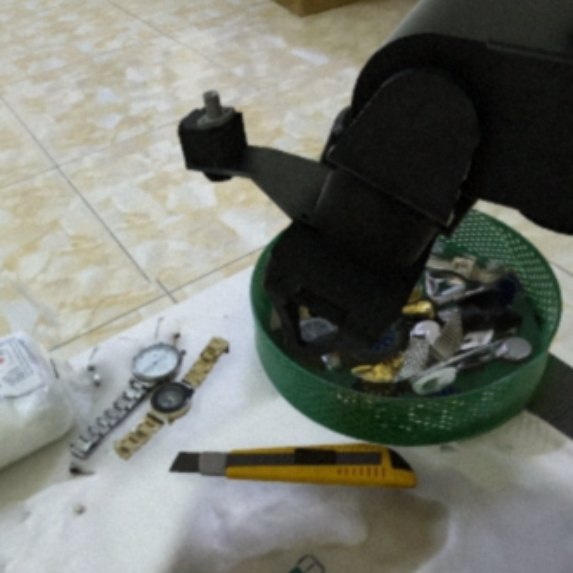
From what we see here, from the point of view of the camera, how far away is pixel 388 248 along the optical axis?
0.879ft

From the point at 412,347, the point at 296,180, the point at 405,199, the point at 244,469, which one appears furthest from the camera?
the point at 412,347

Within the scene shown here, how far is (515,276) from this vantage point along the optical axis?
0.512 meters

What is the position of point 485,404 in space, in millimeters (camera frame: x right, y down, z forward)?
(130, 77, 385)

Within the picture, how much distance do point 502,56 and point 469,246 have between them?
0.363 m

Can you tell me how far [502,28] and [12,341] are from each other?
0.394 meters

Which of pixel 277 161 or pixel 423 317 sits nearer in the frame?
pixel 277 161

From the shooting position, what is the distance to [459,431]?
0.400 m

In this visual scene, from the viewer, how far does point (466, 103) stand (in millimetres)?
200

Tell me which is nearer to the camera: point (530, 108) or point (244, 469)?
point (530, 108)

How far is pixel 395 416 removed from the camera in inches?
15.02

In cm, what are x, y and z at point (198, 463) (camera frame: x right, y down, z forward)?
(-6.1, 12.2, 40.1)

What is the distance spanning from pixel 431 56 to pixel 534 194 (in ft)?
0.201

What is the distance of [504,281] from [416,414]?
0.584 ft

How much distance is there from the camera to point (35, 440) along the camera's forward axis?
40.8cm

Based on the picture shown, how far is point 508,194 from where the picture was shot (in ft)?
0.733

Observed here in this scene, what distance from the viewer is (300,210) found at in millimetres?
287
